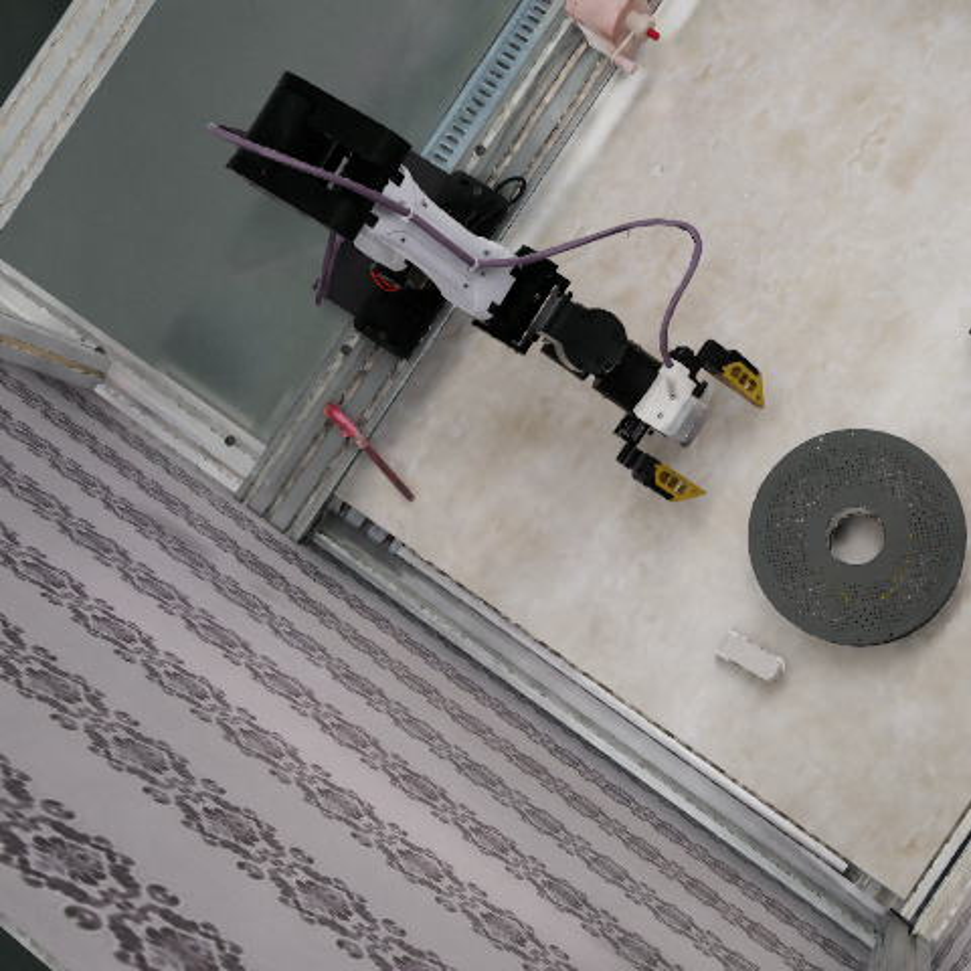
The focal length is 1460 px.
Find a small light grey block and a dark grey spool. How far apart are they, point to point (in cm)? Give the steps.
Small light grey block: pixel (745, 656), depth ≈ 138.3 cm
Dark grey spool: pixel (868, 630), depth ≈ 139.5 cm
Difference across the image ≈ 12.1 cm
Depth difference = 139.5 - 138.3 = 1.2 cm
Total distance = √(difference across the image² + depth difference²) = √(12.1² + 1.2²) = 12.2 cm
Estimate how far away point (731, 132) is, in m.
1.490
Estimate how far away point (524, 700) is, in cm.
150.0
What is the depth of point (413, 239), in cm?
118.1
